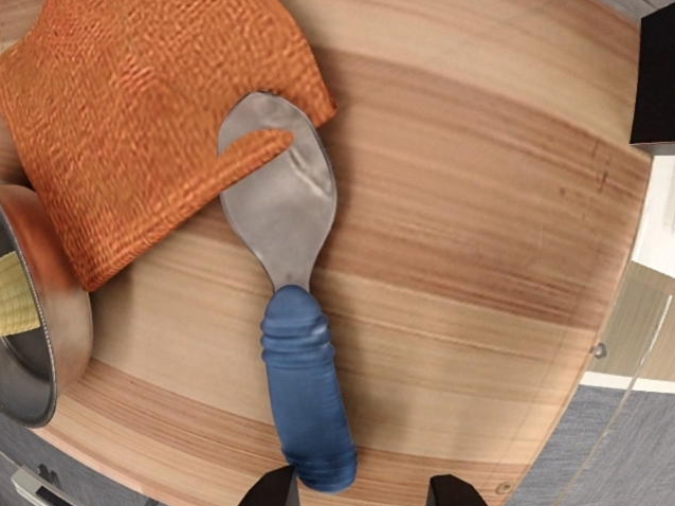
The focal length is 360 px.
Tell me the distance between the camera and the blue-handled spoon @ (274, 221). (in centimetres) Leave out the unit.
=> 9.1
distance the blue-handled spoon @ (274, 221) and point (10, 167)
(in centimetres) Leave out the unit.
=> 12.1
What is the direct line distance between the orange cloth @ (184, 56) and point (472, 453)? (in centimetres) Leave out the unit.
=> 15.7
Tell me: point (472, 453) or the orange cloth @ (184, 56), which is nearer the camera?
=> orange cloth @ (184, 56)
